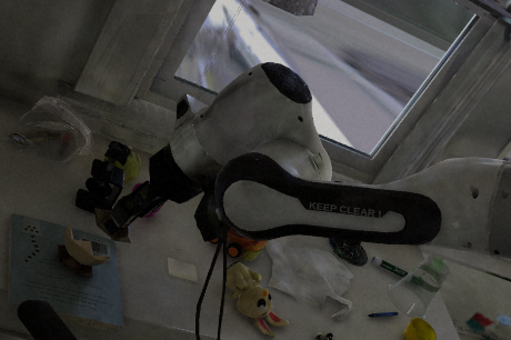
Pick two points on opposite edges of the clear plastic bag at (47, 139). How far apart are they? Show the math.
Actual size ~ 9.9 cm
Opposite edges: (26, 112), (65, 161)
Size in the image = sqrt((65 - 26)**2 + (161 - 112)**2) = 63 px
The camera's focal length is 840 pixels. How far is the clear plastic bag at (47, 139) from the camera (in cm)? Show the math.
Depth = focal length * actual size / size in the image = 840 * 9.9 / 63 = 132.0 cm
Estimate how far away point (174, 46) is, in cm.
149.4
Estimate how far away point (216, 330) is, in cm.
131.1
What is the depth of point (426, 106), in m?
1.70
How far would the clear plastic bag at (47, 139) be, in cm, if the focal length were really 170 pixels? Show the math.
Depth = focal length * actual size / size in the image = 170 * 9.9 / 63 = 26.7 cm
